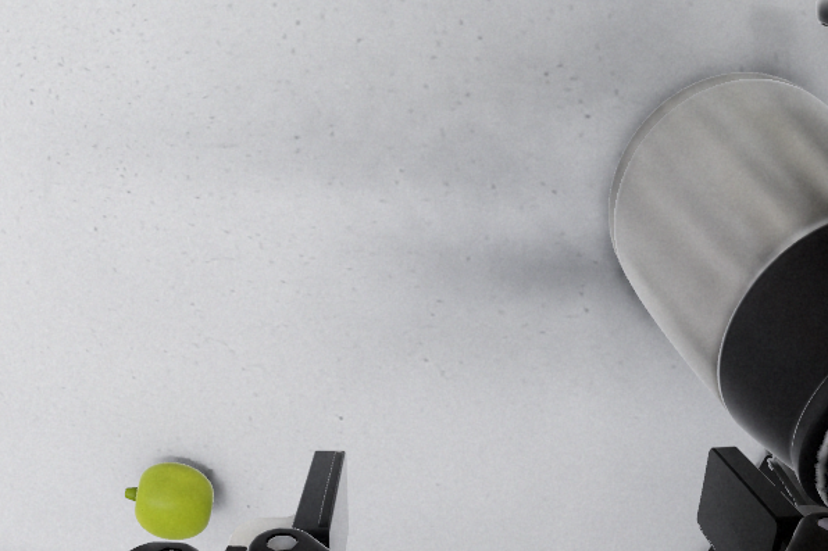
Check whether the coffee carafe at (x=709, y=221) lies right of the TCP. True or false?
True.
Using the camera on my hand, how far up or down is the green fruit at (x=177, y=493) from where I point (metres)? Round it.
0.15 meters down.
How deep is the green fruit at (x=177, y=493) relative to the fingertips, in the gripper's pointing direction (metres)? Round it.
~0.25 meters.
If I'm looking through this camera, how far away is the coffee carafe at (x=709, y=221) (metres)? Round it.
~0.26 meters.
